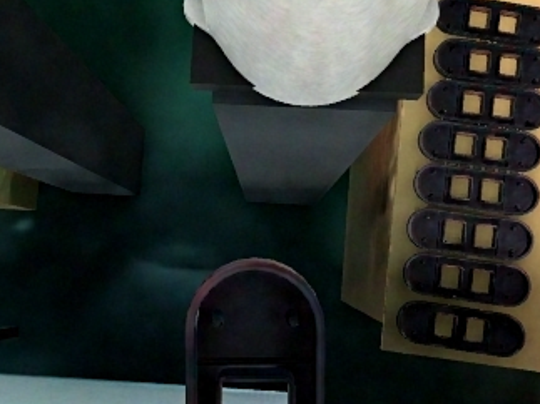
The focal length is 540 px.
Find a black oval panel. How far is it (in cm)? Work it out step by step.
Location: (447, 60)
Edge pixels: (492, 85), (497, 43)
Span in the image = sqrt((497 - 492)^2 + (85 - 43)^2) = 42 px
Real span ≈ 5.2 cm
Distance from the camera = focal length * real span / span in the image = 540 * 5.2 / 42 = 66.9 cm
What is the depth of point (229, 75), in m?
0.40
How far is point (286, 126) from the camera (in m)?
0.47
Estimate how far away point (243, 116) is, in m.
0.44
